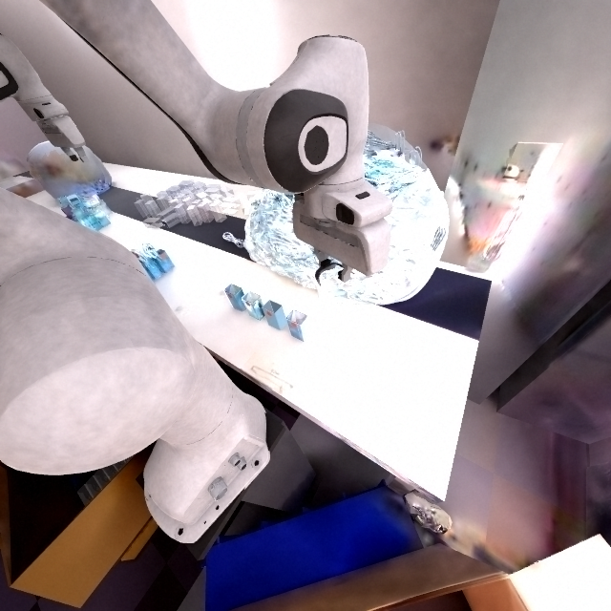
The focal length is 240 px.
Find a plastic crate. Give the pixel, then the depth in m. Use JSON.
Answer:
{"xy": [241, 569], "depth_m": 0.606}

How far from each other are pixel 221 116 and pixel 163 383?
0.887 feet

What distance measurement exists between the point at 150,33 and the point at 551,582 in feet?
2.678

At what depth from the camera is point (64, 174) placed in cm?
137.4

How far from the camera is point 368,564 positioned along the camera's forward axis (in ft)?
1.913

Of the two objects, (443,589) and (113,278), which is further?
(443,589)

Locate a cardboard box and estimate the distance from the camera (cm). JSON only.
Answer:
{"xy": [131, 552], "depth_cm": 82.3}

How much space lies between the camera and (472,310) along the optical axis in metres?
0.572

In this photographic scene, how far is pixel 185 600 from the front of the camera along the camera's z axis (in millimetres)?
765

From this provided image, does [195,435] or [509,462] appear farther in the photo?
[509,462]

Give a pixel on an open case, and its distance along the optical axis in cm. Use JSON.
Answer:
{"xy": [295, 326], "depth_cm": 54.2}

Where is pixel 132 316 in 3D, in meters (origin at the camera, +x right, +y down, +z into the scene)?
(-0.106, 0.007, 0.148)

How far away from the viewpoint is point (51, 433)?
113mm

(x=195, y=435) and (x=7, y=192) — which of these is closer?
(x=7, y=192)

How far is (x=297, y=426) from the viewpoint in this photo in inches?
42.15

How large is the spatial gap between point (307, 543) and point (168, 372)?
74.9cm

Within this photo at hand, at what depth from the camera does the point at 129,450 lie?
0.462 feet

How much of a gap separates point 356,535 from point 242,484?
451 millimetres

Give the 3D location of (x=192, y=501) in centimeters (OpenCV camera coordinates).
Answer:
(-15.6, 27.0, 33.2)

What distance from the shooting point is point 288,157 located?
0.228 metres
